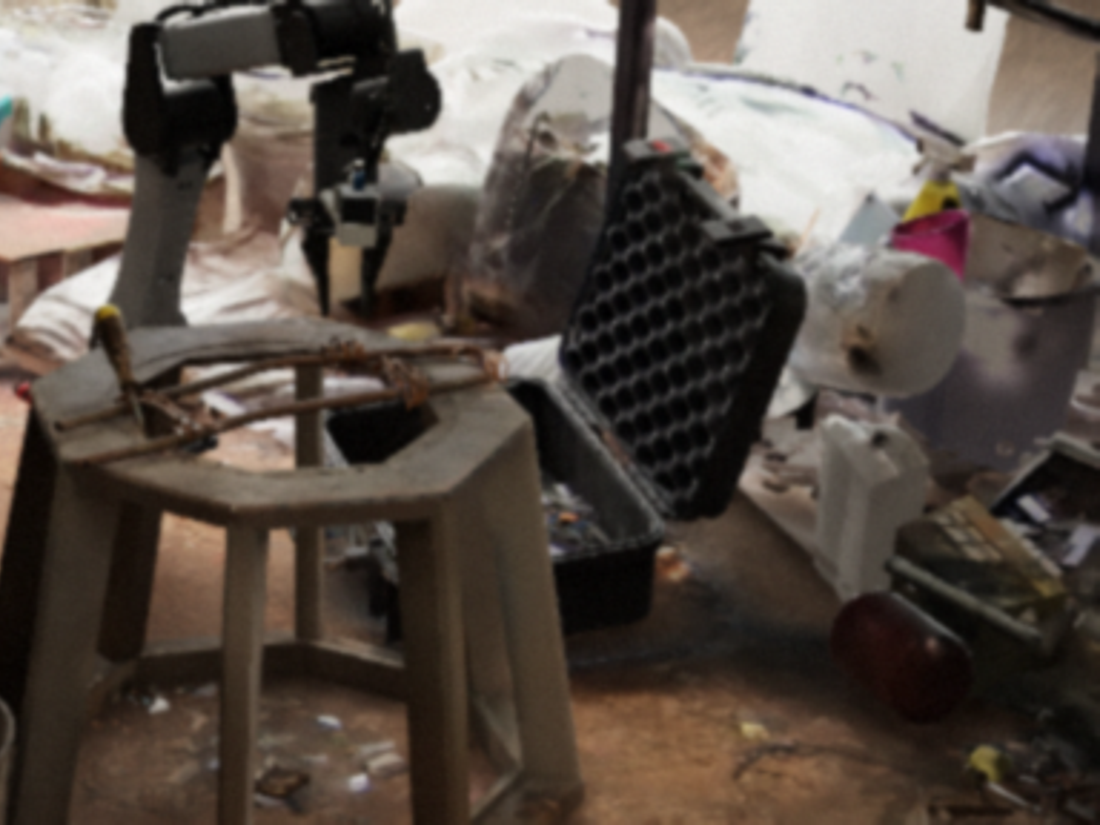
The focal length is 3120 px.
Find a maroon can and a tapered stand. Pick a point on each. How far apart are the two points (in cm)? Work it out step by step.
Maroon can: at (869, 634), depth ~ 286.6 cm
Tapered stand: at (52, 580), depth ~ 249.1 cm
Offset in the image plane ~ 71.5 cm
Depth offset = 286.6 - 249.1 = 37.5 cm
Total distance = sqrt(offset in the image plane**2 + depth offset**2) = sqrt(71.5**2 + 37.5**2) = 80.7 cm
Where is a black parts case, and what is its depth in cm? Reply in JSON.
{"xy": [723, 279], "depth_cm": 296.8}
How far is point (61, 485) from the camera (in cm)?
247.6
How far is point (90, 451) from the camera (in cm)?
247.8
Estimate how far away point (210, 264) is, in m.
3.638
